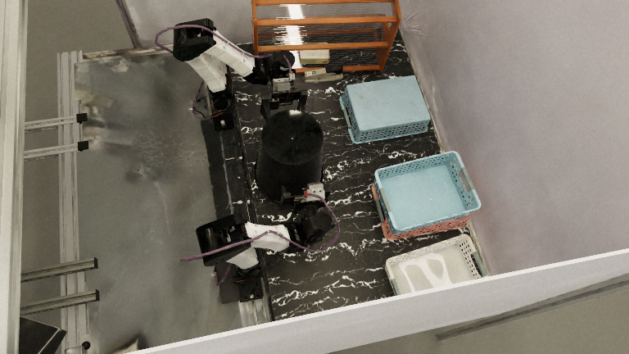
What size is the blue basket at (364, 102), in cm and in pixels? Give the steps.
Actual span ≈ 29.6 cm
Opposite edges: (344, 115), (425, 102)
Span in the image = √((425 - 344)² + (115 - 102)²) = 82 px
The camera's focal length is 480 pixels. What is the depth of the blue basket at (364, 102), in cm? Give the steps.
Distance from the camera = focal length · actual span / span in the image = 480 · 29.6 / 82 = 173.3 cm
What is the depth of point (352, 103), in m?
1.719
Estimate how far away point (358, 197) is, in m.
1.667
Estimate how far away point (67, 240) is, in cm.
152.5
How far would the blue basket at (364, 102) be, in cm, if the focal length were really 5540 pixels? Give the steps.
Distance from the camera = focal length · actual span / span in the image = 5540 · 29.6 / 82 = 1999.8 cm
